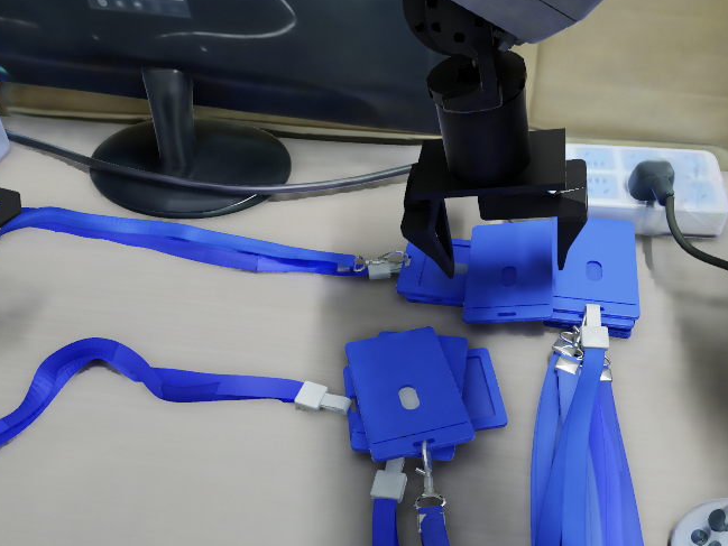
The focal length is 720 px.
- How far are the blue lanyard at pixel (89, 219) and the surface at (613, 142) from each other, in cm?
- 49.0 cm
- Judging from the image, how far is the surface at (555, 415) from the surface at (661, 15), in cm?
- 35.4 cm
- Report the depth value at the blue lanyard at pixel (89, 219). Use cm.
- 66.7 cm
- How much distance separates the camera from the surface at (462, 207), in cm?
- 66.1 cm
- If you measured from the camera, would the surface at (661, 15) or the surface at (555, 415) be closer?
- the surface at (555, 415)
- What's the depth of the surface at (616, 71) in this frame, in cm?
- 63.5 cm
